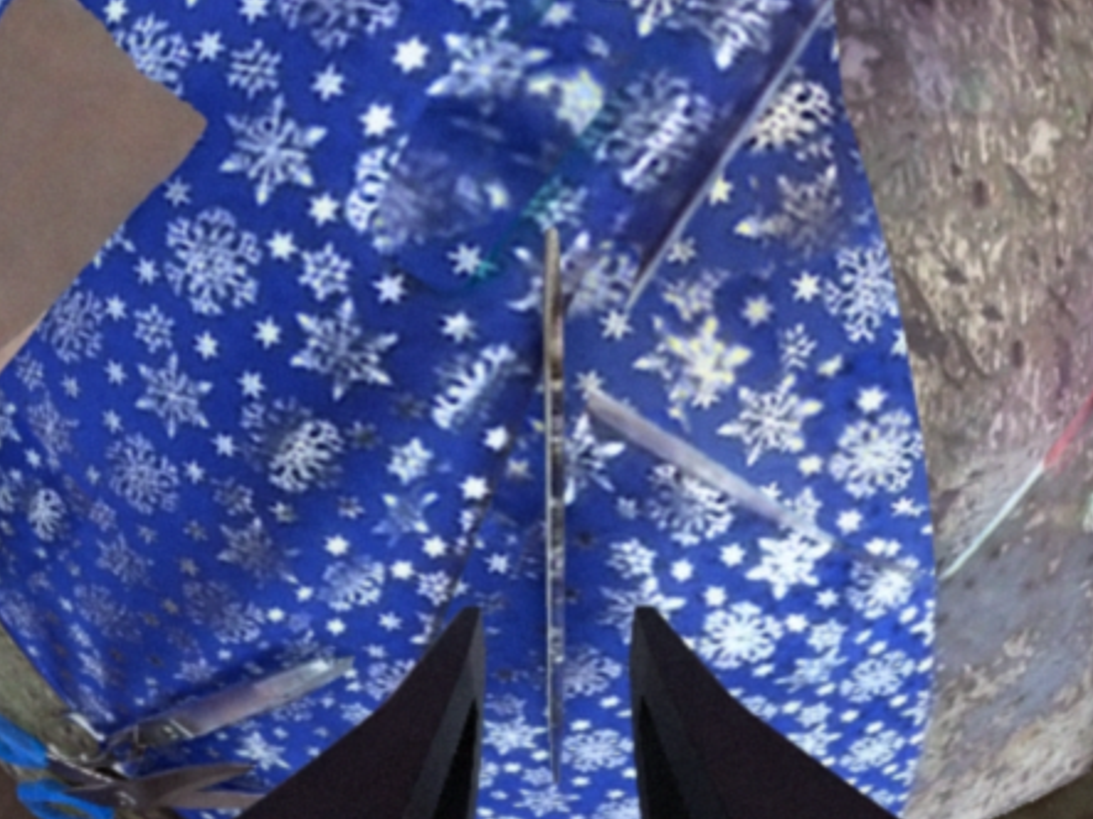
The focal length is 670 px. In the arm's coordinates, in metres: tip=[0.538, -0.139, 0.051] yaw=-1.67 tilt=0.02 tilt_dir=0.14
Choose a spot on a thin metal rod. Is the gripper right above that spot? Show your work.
Thin metal rod: pixel (556, 479)
Spot straight below the gripper: (555, 466)
Offset right in the image ≈ 0.000 m
Offset up in the image ≈ -0.004 m
Image right, in the arm's axes = (cos(yaw), sin(yaw)) = (cos(-1.67), sin(-1.67)) = (-0.099, -0.995)
Image up, in the arm's axes = (-sin(yaw), cos(yaw)) = (0.995, -0.099)
Move = offset right · image right + offset up · image up = 0.000 · (-0.099, -0.995) + (-0.004) · (0.995, -0.099) = (-0.004, 0.000) m
Goal = tip + move = (0.538, -0.139) + (-0.004, 0.000) = (0.534, -0.139) m
Distance to move = √((-0.004)² + 0.000²) = 0.004 m
Lined up (within 0.02 m)? 0.004 < 0.02, so yes
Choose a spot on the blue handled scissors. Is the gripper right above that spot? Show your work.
Blue handled scissors: pixel (188, 788)
Spot straight below the gripper: (555, 466)
Offset right in the image ≈ -0.146 m
Offset up in the image ≈ -0.150 m
Image right, in the arm's axes = (cos(yaw), sin(yaw)) = (cos(-1.67), sin(-1.67)) = (-0.099, -0.995)
Image up, in the arm's axes = (-sin(yaw), cos(yaw)) = (0.995, -0.099)
Move = offset right · image right + offset up · image up = -0.146 · (-0.099, -0.995) + (-0.150) · (0.995, -0.099) = (-0.135, 0.160) m
Goal = tip + move = (0.538, -0.139) + (-0.135, 0.160) = (0.403, 0.021) m
Distance to move = √((-0.135)² + 0.160²) = 0.209 m
Lined up (within 0.02 m)? 0.209 ≥ 0.02, so no
